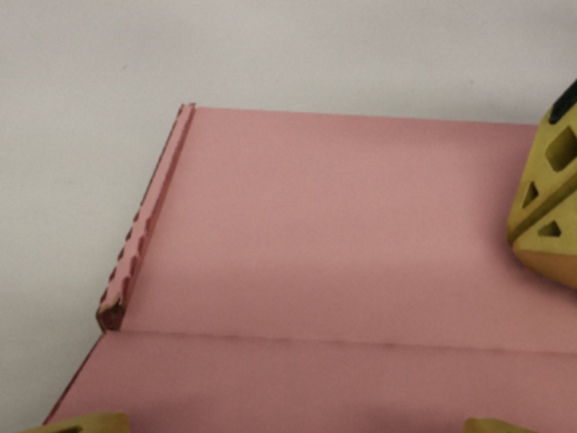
What depth would a depth sensor at the camera report for the spot at 237,218 in millimeters?
Answer:
I'd estimate 174 millimetres.
Does the spot at 4,432 or the spot at 63,10 sit farther from the camera?
Answer:
It would be the spot at 63,10.
Determine the distance from the spot at 513,377 to the spot at 4,432. Answer in millimeters.
Answer:
Close to 146 millimetres.
What is the depth value of the spot at 541,408 in millimeters?
Answer:
Roughly 123 millimetres.
What's the depth to the spot at 445,124 in millimeters?
Answer:
About 207 millimetres.
Checking: how far is the spot at 513,377 from my camera right now in millimeters?
Answer:
131 millimetres.
